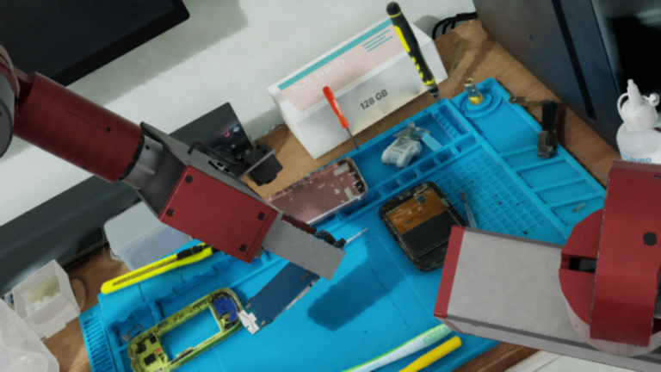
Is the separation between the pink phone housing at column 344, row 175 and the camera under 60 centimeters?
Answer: No
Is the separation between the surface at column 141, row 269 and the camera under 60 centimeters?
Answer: No
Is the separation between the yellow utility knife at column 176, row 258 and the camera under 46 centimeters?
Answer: No
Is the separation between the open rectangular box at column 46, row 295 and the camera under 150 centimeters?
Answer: Yes
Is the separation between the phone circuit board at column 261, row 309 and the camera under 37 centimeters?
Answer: No
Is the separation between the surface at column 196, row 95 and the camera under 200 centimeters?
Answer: Yes
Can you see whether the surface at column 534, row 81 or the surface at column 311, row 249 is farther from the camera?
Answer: The surface at column 534, row 81
